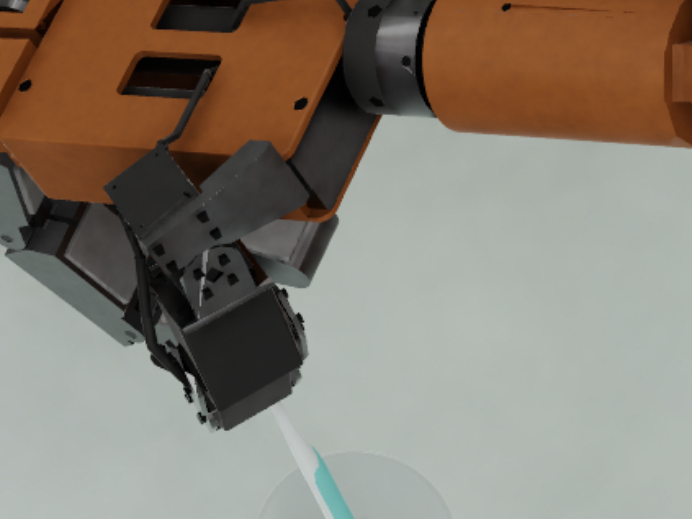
Work out how far the spot at pixel [184, 452] is from the camera's viewpoint. In meters, please. No need to be exact.
1.3
Work out how far the spot at pixel [663, 20] is from the camera's viewpoint. In meters, please. No need to be exact.
1.0
Work out how far the spot at pixel [174, 61] is from the camera's viewpoint. In meters, please. No need to be exact.
1.1
Work out how far the spot at pixel [655, 397] is from the camera's viewpoint. In meters, please. No need to be exact.
1.3
Work out how far the spot at pixel [103, 374] is from the camera's viewpoint. In meters, please. No need to be exact.
1.3
Work out how far the spot at pixel [617, 99] is from the camera's viewpoint. In meters, please. No need to be exact.
1.0
